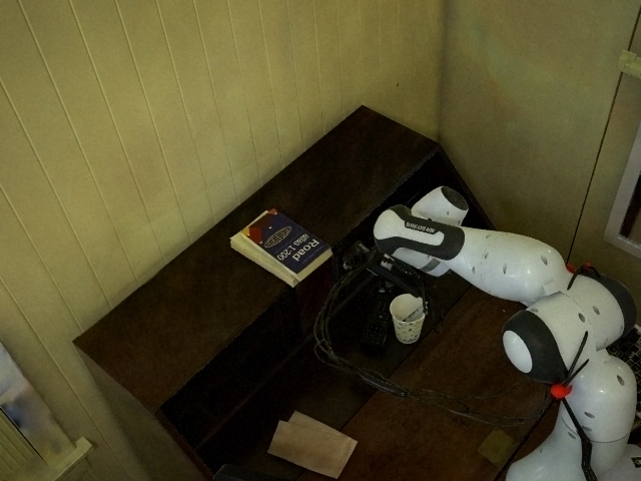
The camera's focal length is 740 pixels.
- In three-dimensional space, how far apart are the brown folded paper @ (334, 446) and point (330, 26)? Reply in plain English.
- The 3D distance between the brown folded paper @ (334, 446) and point (330, 26) comes to 1.01m.
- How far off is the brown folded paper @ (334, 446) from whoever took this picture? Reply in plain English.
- The brown folded paper @ (334, 446) appears at a camera distance of 1.69m.
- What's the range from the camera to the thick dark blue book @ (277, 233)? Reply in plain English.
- The distance from the camera to the thick dark blue book @ (277, 233) is 1.73m.
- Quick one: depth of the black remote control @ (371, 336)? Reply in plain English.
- Measured from the camera, the black remote control @ (371, 336) is 1.86m away.
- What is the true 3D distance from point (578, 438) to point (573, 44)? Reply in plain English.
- Going straight from point (578, 438) to point (573, 44) covers 1.24m.
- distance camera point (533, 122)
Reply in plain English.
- Point (533, 122) has a depth from the camera of 2.28m.
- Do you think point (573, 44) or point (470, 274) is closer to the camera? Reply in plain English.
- Of the two, point (573, 44) and point (470, 274), the one nearest the camera is point (470, 274).
